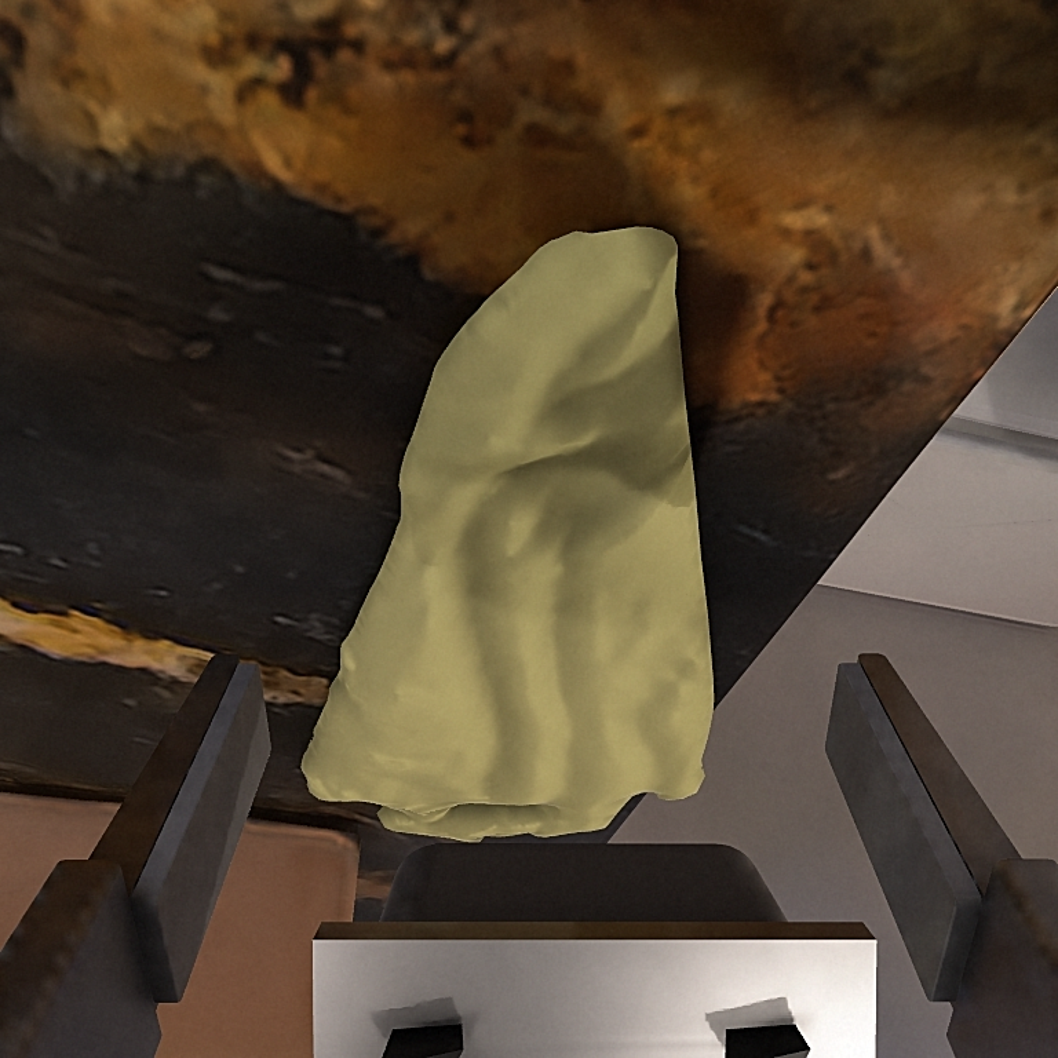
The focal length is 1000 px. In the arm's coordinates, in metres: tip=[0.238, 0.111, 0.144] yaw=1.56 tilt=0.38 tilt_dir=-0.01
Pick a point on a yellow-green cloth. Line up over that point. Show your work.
Yellow-green cloth: at (551, 542)
Where the gripper would land: (544, 458)
Error right in the picture ≈ 0.002 m
Error up in the picture ≈ -0.025 m
Picture right, in the arm's axes = (cos(yaw), sin(yaw)) = (cos(1.56), sin(1.56)) = (0.011, 1.000)
Picture up, in the arm's axes = (-sin(yaw), cos(yaw)) = (-1.000, 0.011)
Move = error right × picture right + error up × picture up = 0.002 × (0.011, 1.000) + (-0.025) × (-1.000, 0.011) = (0.025, 0.002) m
Target = tip + move = (0.238, 0.111) + (0.025, 0.002) = (0.263, 0.113) m
Length of the move = √(0.025² + 0.002²) = 0.025 m
Lined up to begin with (within 0.02 m)? 0.025 ≥ 0.02, so no
